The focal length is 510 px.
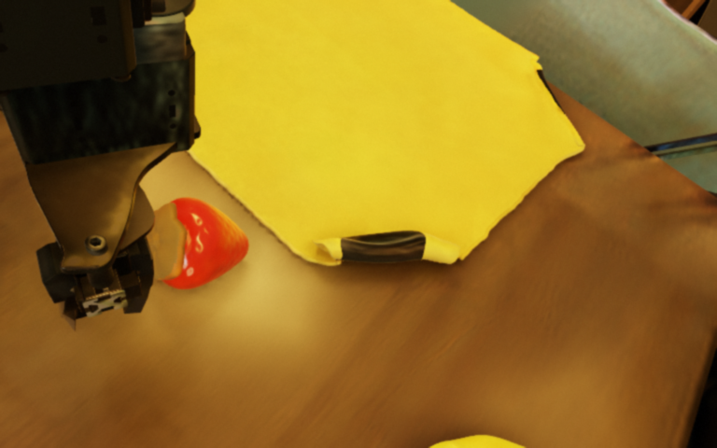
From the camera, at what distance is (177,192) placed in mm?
270

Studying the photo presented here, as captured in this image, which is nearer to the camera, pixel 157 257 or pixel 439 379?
pixel 157 257

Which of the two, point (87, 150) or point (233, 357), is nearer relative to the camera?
point (87, 150)

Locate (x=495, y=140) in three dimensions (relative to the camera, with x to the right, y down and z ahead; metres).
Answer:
(0.098, -0.060, 0.361)

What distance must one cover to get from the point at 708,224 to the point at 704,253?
0.033 m

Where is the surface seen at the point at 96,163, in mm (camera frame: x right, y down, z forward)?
(-74, -17, 144)

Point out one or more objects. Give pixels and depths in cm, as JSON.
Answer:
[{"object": "red strawberry", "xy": [188, 256], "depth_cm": 21.3}]

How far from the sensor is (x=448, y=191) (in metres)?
0.319

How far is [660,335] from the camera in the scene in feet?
0.981

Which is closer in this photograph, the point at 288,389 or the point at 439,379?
the point at 288,389

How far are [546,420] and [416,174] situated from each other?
0.158 m

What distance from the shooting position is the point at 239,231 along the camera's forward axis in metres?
0.239

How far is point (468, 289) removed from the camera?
0.282 meters

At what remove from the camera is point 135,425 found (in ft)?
0.663

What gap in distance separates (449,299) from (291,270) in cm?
8.7

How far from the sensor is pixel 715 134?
37.8cm

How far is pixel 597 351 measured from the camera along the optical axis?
0.921 ft

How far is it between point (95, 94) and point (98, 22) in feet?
0.133
